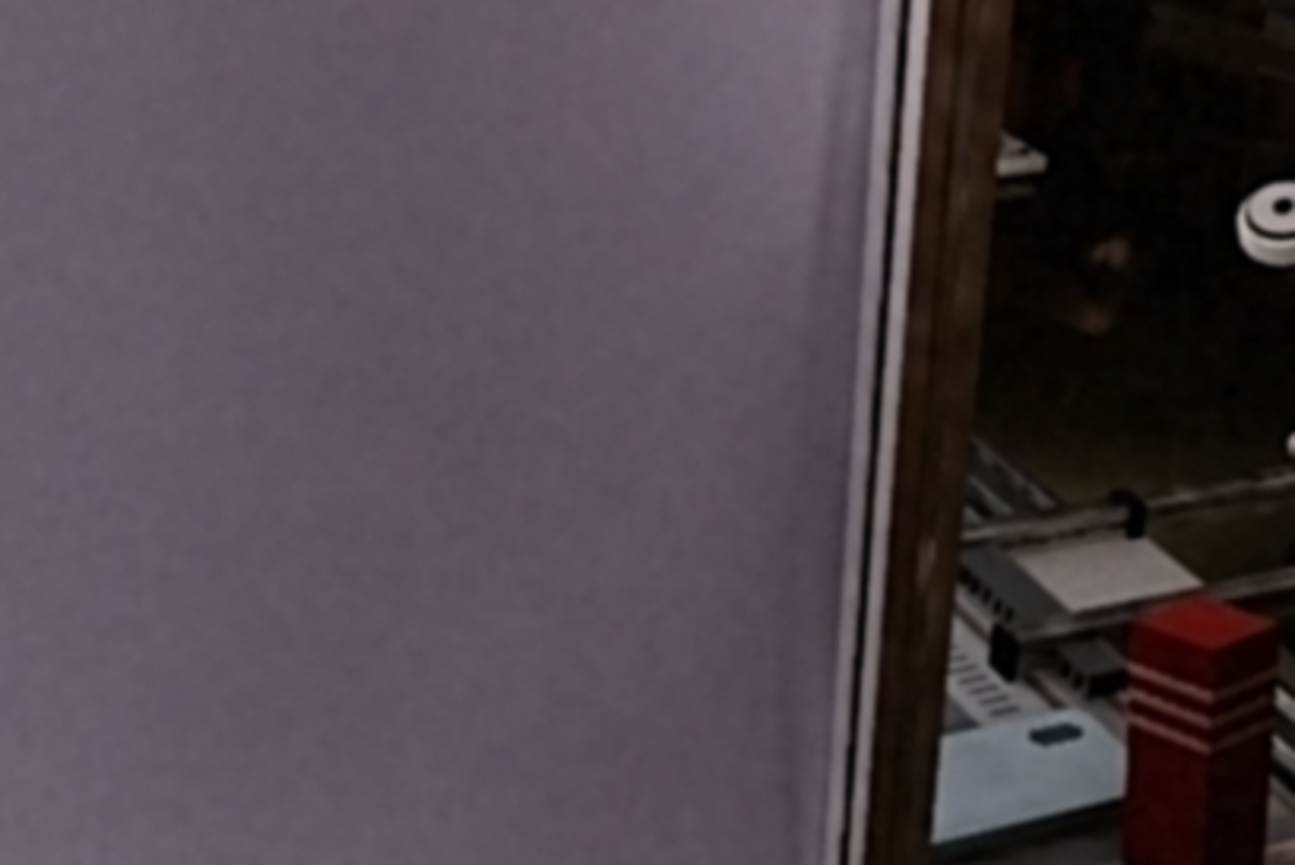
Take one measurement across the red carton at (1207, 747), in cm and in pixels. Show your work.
Real size ≈ 6.4 cm
Endpoints: (1127, 745), (1272, 749)
Size in pixels = sqrt((1272 - 1127)^2 + (749 - 745)^2) = 145 px
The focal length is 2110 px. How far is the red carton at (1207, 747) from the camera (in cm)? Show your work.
Depth = focal length * real size / size in pixels = 2110 * 6.4 / 145 = 93.1 cm
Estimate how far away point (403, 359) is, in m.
0.62
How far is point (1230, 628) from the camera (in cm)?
90.7
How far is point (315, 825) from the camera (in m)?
0.69
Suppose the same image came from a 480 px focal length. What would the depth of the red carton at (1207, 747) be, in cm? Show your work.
Depth = focal length * real size / size in pixels = 480 * 6.4 / 145 = 21.2 cm
